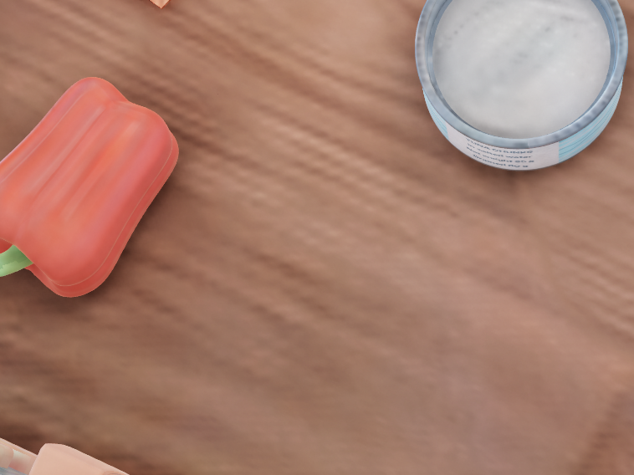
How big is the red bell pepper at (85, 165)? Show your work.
Actual span ≈ 6.4 cm
Edges: (16, 271), (128, 101)
Apparent span = √((128 − 16)² + (271 − 101)²) = 204 px
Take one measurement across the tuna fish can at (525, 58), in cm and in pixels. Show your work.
Actual span ≈ 6.4 cm
Edges: (415, 58), (627, 58)
Apparent span = 627 − 415 = 212 px
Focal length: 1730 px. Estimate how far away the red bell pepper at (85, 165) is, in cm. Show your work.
Depth = focal length × actual span / apparent span = 1730 × 6.4 / 204 = 54.3 cm
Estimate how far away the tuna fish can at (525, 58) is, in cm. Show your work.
Depth = focal length × actual span / apparent span = 1730 × 6.4 / 212 = 52.2 cm
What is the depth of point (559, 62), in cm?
53.6
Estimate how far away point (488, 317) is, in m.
0.544
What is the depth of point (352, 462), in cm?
53.9
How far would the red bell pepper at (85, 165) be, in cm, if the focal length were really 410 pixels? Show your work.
Depth = focal length × actual span / apparent span = 410 × 6.4 / 204 = 12.9 cm
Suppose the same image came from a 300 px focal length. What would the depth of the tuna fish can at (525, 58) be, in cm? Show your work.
Depth = focal length × actual span / apparent span = 300 × 6.4 / 212 = 9.1 cm
